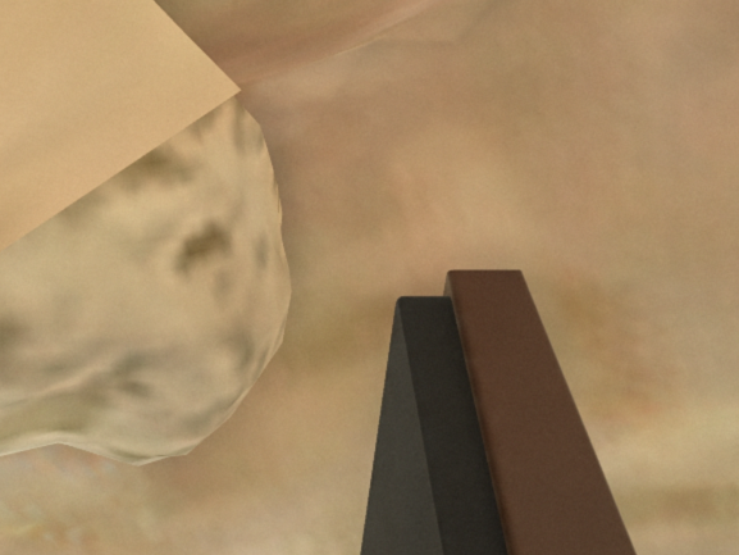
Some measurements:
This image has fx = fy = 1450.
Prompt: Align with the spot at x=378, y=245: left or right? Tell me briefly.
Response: Easy: right.

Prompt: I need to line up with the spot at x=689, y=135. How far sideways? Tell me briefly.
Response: Just about 1.9 inches to the right.

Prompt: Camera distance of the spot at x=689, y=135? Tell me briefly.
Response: 4.1 inches, roughly.

